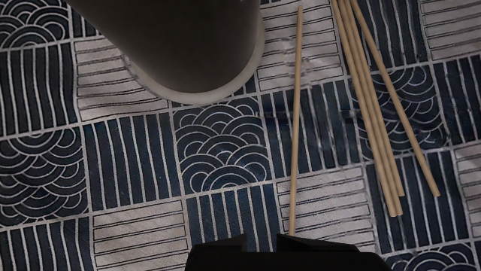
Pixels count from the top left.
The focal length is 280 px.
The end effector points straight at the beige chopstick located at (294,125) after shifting 0.033 meters right and 0.071 meters up.
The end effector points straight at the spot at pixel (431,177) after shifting 0.145 meters right and 0.029 meters up.
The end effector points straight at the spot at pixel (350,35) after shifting 0.082 meters right and 0.148 meters up.
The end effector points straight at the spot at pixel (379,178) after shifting 0.103 meters right and 0.027 meters up.
